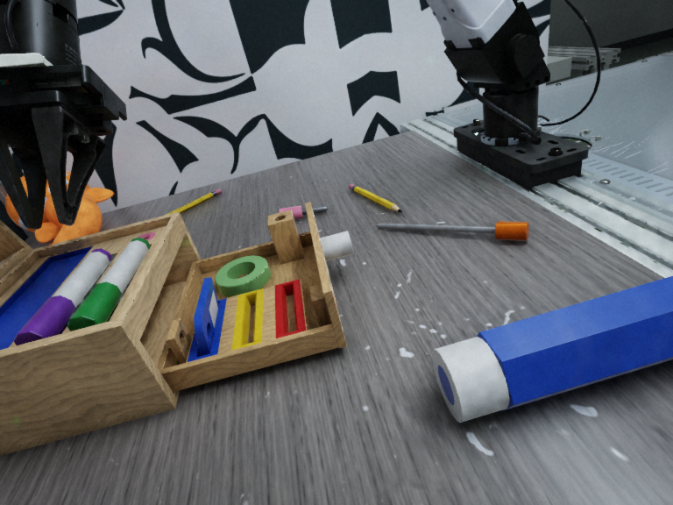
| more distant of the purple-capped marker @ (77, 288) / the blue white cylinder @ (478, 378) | purple-capped marker |
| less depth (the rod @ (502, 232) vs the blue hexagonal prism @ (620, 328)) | blue hexagonal prism |
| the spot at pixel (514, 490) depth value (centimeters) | 18 |
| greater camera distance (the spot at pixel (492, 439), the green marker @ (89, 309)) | green marker @ (89, 309) |
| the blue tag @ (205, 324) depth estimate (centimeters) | 28 |
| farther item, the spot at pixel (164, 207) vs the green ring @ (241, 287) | spot at pixel (164, 207) |
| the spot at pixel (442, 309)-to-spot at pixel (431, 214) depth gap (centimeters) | 13 |
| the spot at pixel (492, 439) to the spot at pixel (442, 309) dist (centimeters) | 11 |
